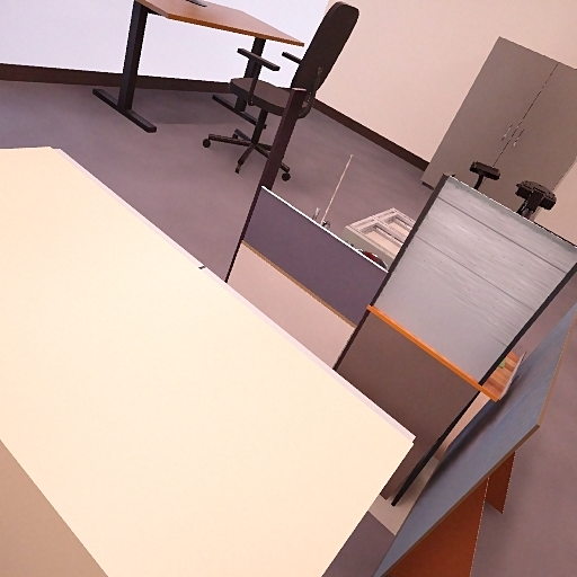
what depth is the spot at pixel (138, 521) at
0.446 meters.
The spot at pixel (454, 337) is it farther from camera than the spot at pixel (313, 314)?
No.
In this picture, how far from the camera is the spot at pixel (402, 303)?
1.231 meters.
